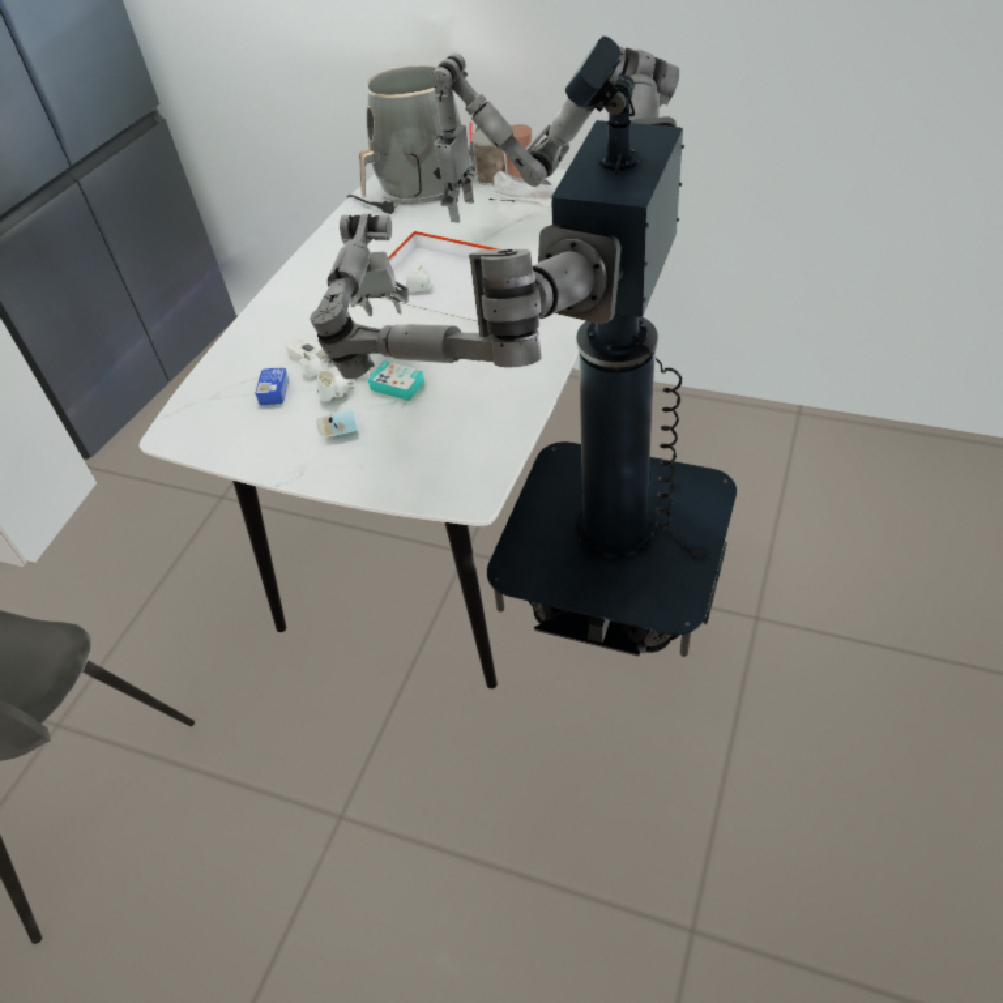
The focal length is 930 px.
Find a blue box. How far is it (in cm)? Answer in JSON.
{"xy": [267, 387], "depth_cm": 198.9}
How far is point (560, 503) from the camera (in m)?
2.379
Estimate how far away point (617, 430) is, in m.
1.957
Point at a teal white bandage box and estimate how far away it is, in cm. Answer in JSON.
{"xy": [400, 376], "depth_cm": 197.7}
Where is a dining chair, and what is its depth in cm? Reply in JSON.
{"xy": [35, 651], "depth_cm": 190.9}
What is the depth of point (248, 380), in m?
2.059
